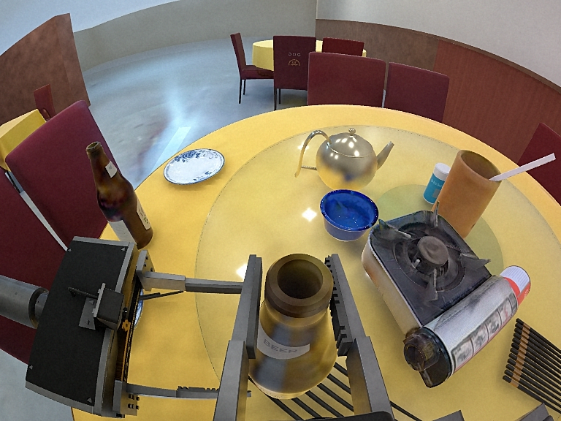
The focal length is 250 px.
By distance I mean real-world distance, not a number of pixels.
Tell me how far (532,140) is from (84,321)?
177.6 centimetres

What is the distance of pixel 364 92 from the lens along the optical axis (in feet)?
3.83

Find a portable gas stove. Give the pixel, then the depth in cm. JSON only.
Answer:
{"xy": [452, 330], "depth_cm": 21.1}

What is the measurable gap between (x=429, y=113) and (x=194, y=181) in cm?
137.4

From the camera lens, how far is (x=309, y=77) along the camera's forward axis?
1132mm

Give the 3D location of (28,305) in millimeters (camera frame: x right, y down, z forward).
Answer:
(-226, 86, 127)

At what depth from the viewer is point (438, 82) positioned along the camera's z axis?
110.0 centimetres

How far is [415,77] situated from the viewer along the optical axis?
1101mm

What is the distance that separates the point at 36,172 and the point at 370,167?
3.151 ft

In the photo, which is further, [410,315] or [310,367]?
[410,315]

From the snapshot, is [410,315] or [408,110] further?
[408,110]

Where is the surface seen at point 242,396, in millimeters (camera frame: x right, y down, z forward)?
(-13, 63, 66)

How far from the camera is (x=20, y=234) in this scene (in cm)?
43.6

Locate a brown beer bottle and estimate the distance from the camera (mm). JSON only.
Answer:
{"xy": [125, 204], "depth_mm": 361}

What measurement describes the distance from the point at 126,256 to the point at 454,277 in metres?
0.41

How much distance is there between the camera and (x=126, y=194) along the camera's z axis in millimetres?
361

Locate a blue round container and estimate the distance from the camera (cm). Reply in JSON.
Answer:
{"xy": [338, 212], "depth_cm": 46.2}

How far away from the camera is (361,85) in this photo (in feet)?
3.75

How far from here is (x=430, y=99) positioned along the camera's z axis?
45.92 inches

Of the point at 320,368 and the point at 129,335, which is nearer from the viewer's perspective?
the point at 320,368
